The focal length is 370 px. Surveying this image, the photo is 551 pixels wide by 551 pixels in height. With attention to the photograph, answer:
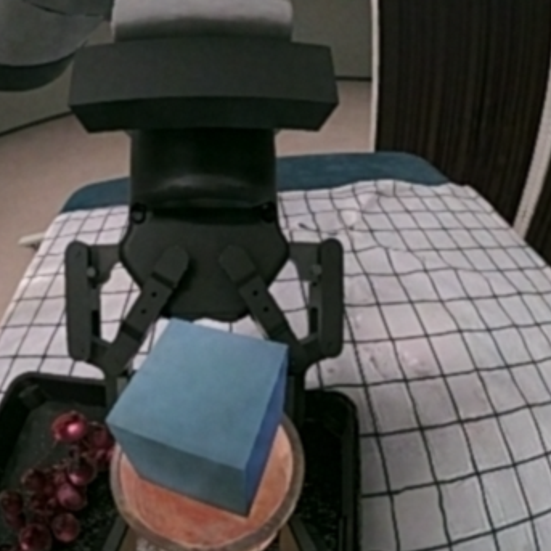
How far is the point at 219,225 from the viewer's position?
17.5 centimetres

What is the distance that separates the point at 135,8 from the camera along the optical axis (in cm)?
9.8

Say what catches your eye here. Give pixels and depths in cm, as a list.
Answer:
- dark red grapes [47,485]: 18.7 cm
- light blue block [203,453]: 10.0 cm

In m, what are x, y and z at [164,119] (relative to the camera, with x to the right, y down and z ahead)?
(-0.038, -0.057, 0.124)

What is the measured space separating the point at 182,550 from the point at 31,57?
0.854 feet

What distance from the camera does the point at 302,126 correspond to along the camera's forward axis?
5.39 inches

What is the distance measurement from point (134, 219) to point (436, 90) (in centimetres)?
100.4

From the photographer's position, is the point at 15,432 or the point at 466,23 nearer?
the point at 15,432

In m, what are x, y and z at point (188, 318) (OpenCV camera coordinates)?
(-0.040, 0.020, 0.171)

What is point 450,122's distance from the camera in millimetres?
898

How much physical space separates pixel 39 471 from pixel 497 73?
1.09 meters

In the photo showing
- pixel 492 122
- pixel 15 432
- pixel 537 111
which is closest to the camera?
pixel 15 432

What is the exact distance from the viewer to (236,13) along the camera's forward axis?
10.5 cm

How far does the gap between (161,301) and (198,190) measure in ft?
0.17

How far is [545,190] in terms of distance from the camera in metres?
0.75

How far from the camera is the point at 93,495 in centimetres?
21.2

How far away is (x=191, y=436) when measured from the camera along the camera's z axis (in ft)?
0.34

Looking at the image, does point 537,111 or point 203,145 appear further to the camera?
point 537,111
